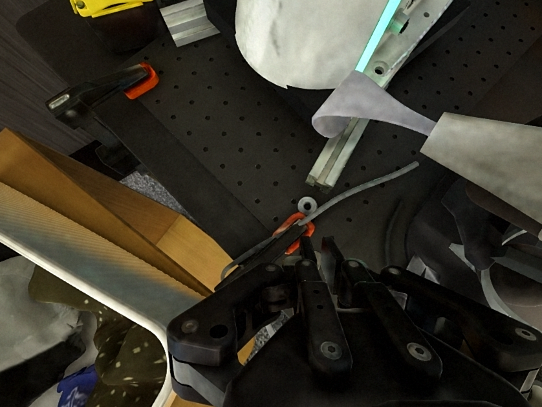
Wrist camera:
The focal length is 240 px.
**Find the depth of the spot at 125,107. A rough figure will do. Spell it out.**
twenty-eight centimetres

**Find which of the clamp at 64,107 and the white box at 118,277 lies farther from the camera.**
the clamp

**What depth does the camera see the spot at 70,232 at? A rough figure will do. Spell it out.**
twenty-five centimetres

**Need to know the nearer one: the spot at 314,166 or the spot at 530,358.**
the spot at 530,358

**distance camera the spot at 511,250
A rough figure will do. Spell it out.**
thirteen centimetres

